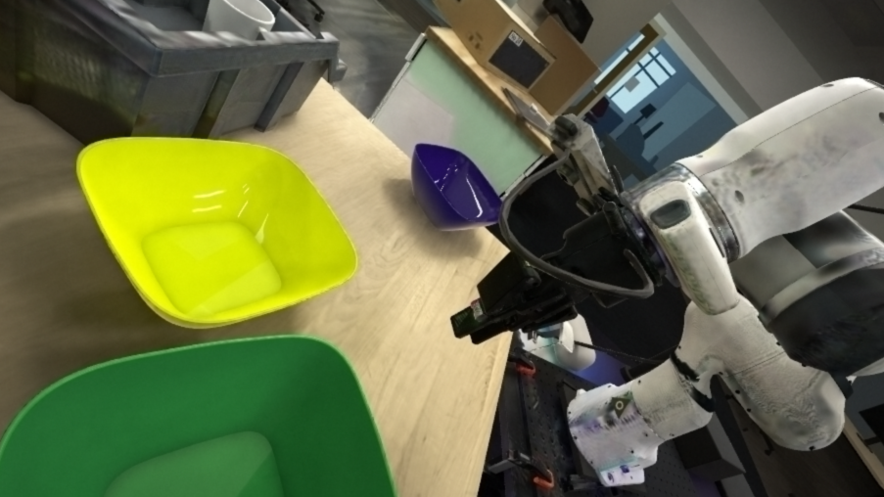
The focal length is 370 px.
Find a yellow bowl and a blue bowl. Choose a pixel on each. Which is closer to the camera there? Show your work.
Yellow bowl: at (255, 226), depth ≈ 44.9 cm
Blue bowl: at (456, 178), depth ≈ 82.9 cm
Compare the depths: 44.9 < 82.9
Answer: yellow bowl
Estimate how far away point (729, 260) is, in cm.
27.4
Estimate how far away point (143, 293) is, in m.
0.265
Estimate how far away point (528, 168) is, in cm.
194.0
